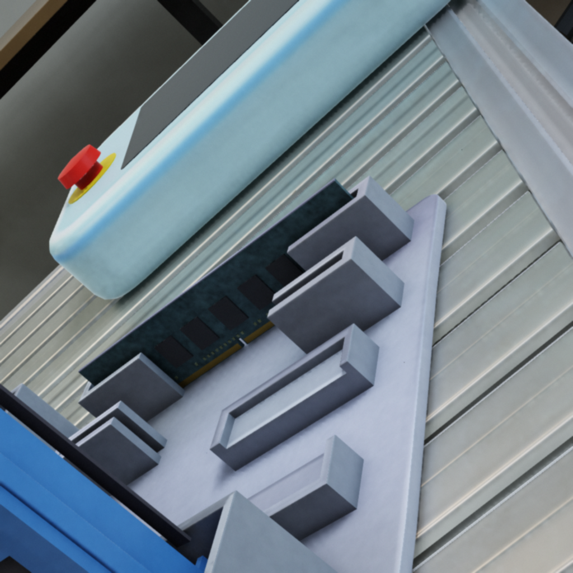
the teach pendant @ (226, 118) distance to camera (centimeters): 58.0
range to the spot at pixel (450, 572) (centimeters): 26.1
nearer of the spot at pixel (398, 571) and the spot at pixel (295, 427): spot at pixel (398, 571)
